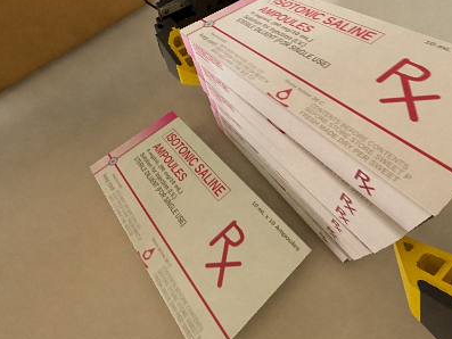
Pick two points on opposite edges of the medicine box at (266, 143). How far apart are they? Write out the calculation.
Actual size ~ 22.1 cm
Endpoints: (198, 78), (378, 250)
Apparent size = sqrt((378 - 198)**2 + (250 - 78)**2) = 249 px
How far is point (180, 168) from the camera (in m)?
0.238
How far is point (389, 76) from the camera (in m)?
0.134
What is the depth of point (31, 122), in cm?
36.9
